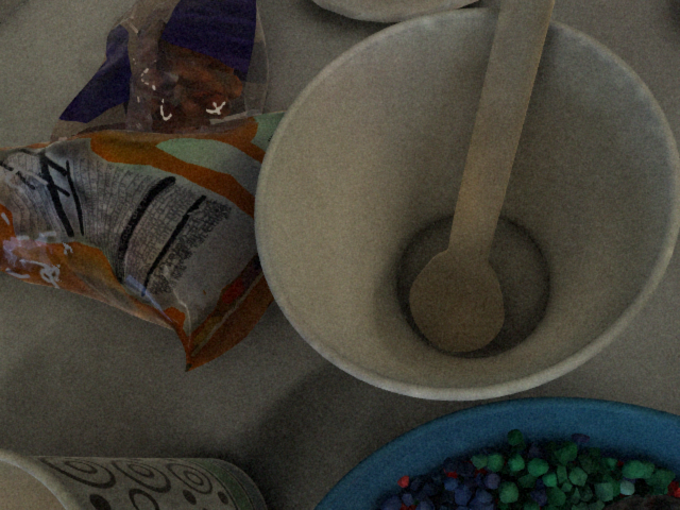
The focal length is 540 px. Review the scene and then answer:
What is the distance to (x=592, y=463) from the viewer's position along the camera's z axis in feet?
0.514

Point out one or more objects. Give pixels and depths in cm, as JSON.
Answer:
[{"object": "spoon", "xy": [457, 294], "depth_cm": 19.9}]

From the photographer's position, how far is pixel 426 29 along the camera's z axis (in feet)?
0.421

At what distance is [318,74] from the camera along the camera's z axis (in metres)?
0.130

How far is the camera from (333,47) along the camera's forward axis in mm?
269

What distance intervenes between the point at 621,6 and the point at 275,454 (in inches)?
9.53

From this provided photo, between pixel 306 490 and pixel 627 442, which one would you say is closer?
pixel 627 442

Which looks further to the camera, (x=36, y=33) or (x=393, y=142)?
(x=36, y=33)

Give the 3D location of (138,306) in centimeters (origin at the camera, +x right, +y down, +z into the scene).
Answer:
(-7.4, 1.9, 19.8)

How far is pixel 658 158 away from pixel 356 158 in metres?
0.080

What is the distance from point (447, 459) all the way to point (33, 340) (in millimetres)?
222

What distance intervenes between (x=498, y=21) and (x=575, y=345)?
71mm

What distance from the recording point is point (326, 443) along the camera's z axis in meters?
0.221

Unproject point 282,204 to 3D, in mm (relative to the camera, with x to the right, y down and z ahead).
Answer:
(-15, -13, 135)

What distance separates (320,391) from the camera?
0.228 meters

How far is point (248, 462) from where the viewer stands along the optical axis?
229mm

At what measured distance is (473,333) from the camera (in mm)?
202

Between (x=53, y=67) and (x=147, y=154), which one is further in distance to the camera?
(x=53, y=67)
